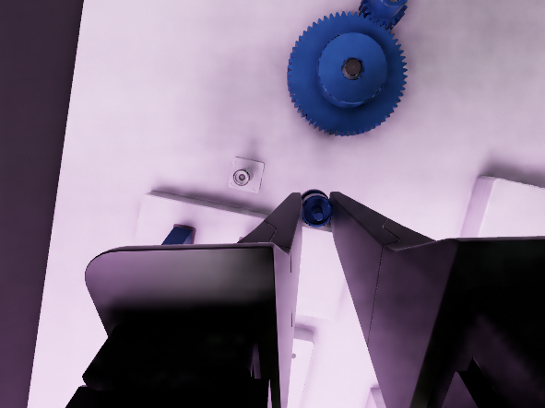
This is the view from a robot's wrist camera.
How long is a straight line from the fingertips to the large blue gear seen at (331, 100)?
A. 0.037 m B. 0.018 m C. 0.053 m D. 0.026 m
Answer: C.
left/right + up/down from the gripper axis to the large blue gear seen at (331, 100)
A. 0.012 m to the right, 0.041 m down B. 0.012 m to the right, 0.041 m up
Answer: B.
